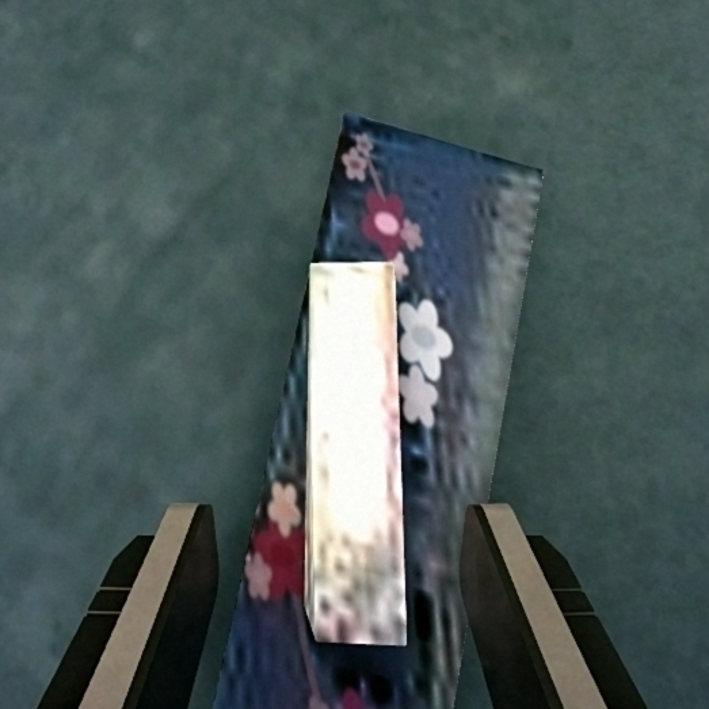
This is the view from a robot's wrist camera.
Q: Which one is less deep in the scene, pixel (x=358, y=675) or pixel (x=174, y=705)?
A: pixel (x=174, y=705)
Q: Find the real distance, not the image one, between pixel (x=174, y=705) and pixel (x=387, y=269).
A: ~9 cm
Q: Where along the depth axis is pixel (x=477, y=152), counting from the camera?
A: ~13 cm
Q: does pixel (x=324, y=297) exceed 7 cm in distance from the camera
Yes or no?
A: yes
Q: distance from pixel (x=487, y=305) to pixel (x=477, y=152)?
A: ~4 cm
Q: Give me the depth of pixel (x=603, y=656).
A: ~7 cm
Q: What's the range from the camera to pixel (x=487, y=305)?
A: ~12 cm
